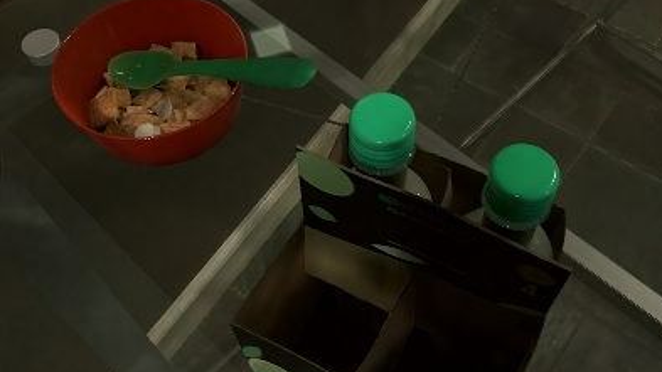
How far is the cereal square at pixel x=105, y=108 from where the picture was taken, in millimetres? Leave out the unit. 476
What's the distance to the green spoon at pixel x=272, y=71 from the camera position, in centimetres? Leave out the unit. 43.9
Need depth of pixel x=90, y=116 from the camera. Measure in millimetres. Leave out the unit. 478
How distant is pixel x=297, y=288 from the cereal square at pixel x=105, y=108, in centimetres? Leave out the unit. 19.7
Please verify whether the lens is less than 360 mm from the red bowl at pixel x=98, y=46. Nope
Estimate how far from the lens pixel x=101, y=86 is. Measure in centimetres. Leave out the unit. 50.5
